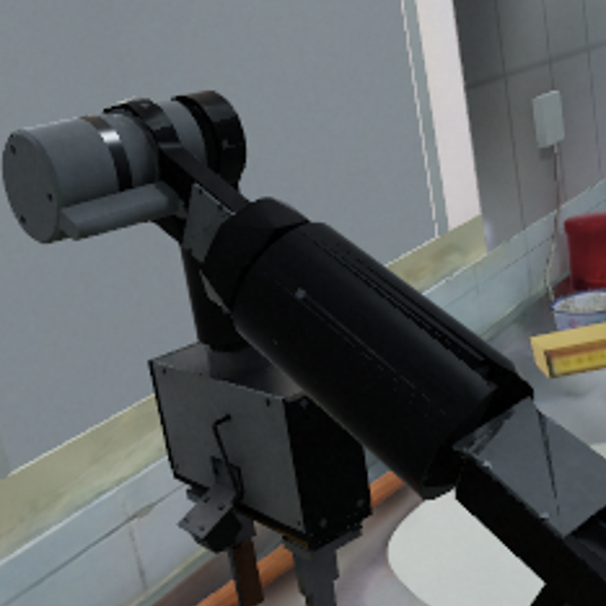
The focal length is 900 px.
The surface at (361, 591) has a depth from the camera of 89.2 centimeters.
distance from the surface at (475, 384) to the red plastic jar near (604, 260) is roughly 142.9 centimeters
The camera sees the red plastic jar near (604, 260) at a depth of 168.3 centimeters.
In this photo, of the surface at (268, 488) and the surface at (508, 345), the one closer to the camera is the surface at (268, 488).
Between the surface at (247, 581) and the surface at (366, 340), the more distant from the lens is the surface at (247, 581).
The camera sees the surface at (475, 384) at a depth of 33.4 centimeters.
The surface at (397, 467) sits 34.8 centimeters from the camera.
